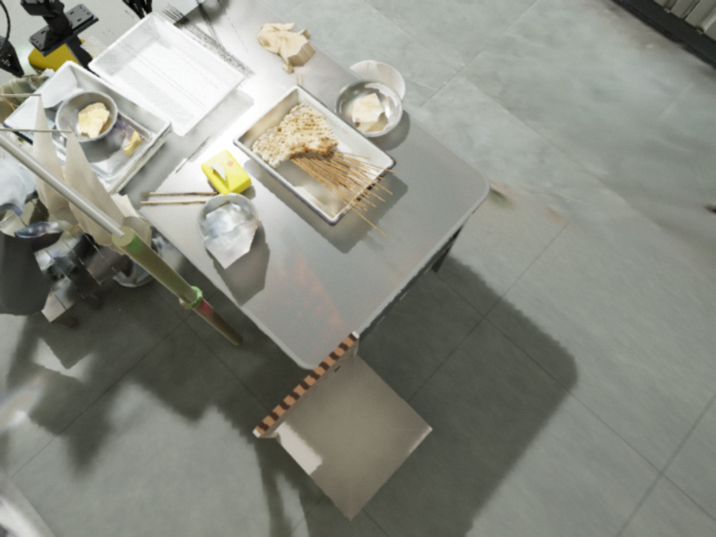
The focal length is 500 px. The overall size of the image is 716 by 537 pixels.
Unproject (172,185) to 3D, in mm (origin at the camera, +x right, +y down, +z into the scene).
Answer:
(-535, -241, 1448)

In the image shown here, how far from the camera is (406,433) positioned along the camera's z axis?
150.2 centimetres

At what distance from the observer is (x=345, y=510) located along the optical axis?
1.431 m

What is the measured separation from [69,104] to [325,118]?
0.745m

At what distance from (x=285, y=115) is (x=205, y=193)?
34.0 centimetres

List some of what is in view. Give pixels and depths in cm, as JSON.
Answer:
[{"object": "meat", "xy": [278, 140], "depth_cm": 142.8}, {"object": "yellow packet", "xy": [232, 180], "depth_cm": 141.3}, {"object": "beige jagged chunk", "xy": [279, 40], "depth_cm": 158.1}, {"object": "metal bowl", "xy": [235, 235], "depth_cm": 134.0}]

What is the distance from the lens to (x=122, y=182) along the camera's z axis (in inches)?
54.14

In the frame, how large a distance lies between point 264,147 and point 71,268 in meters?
0.879

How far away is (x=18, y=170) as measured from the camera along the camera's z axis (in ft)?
5.185

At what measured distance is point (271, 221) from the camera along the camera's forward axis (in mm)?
1418

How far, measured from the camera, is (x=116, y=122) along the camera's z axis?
148.4 centimetres

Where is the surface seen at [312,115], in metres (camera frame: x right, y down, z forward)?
(-0.133, -0.452, 1.474)

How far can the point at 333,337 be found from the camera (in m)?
1.316

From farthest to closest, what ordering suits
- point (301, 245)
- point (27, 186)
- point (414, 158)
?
point (27, 186) > point (414, 158) > point (301, 245)

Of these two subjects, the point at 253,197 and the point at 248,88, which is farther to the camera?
the point at 248,88

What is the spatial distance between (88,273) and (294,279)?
0.868 meters

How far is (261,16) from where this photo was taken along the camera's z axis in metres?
1.652

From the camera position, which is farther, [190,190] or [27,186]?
[27,186]
